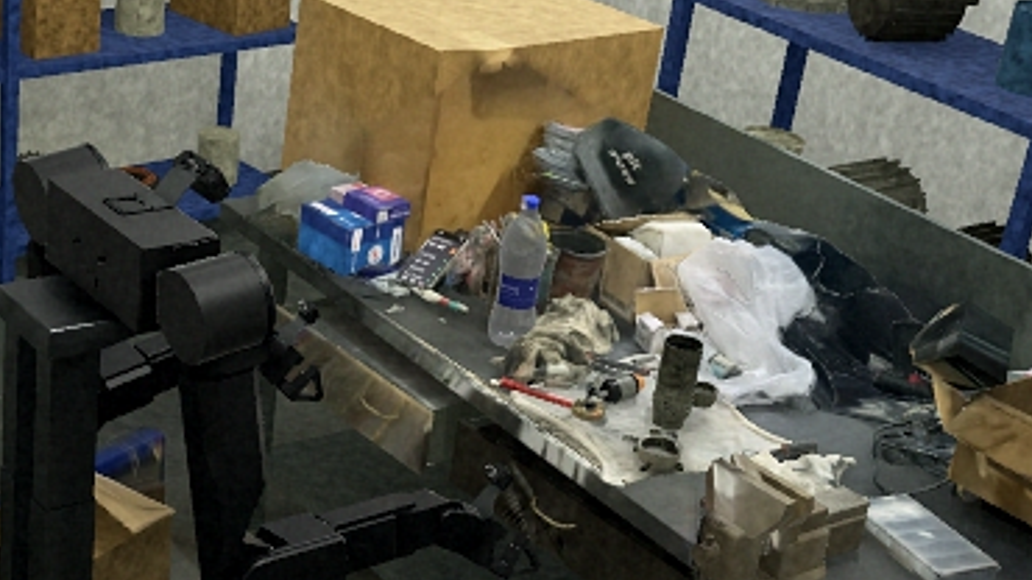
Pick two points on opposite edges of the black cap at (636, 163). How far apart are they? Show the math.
Actual size ≈ 15.9 cm
Endpoints: (599, 200), (658, 142)
Size in the image = √((658 - 599)² + (200 - 142)²) = 83 px
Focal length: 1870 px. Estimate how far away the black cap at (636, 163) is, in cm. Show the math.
Distance = focal length × actual size / size in the image = 1870 × 15.9 / 83 = 358.2 cm
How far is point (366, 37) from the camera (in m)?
3.52
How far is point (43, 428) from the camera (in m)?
2.41
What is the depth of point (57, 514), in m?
2.46
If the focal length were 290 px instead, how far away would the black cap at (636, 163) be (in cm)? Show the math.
Distance = focal length × actual size / size in the image = 290 × 15.9 / 83 = 55.6 cm
